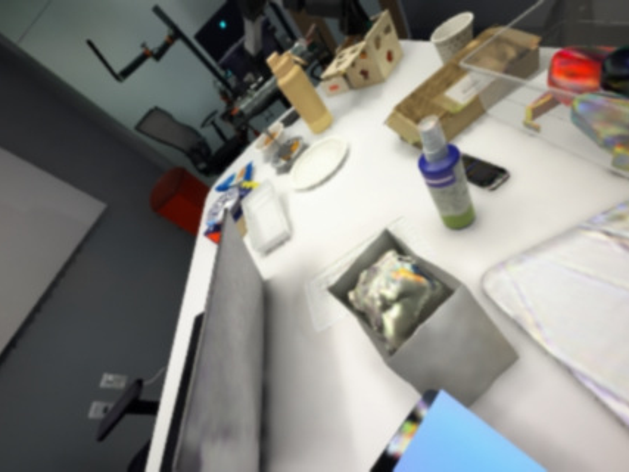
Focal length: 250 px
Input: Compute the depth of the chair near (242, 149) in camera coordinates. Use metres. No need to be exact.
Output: Roughly 2.48 m.
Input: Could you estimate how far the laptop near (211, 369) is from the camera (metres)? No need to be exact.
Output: Roughly 0.30 m.
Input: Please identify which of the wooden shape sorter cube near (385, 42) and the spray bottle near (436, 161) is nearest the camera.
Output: The spray bottle.
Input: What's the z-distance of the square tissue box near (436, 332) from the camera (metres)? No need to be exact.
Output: Roughly 0.22 m.
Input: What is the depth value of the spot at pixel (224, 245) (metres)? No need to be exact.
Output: Roughly 0.41 m.
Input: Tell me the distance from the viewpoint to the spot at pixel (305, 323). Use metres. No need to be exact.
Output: Roughly 0.47 m.
